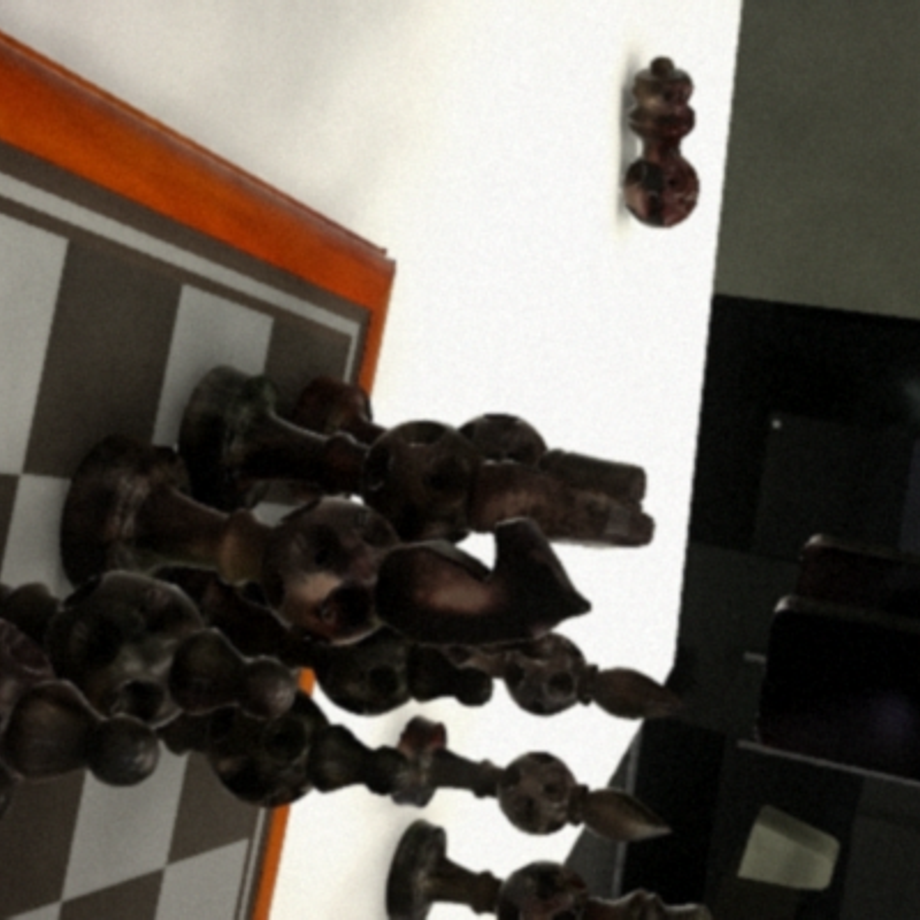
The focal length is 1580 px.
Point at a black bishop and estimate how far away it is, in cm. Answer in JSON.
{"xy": [543, 794], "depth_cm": 49.3}
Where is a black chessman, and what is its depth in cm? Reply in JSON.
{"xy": [355, 555], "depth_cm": 26.0}
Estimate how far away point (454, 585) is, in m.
0.259
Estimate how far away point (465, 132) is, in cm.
47.2
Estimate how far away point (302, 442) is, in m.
0.306
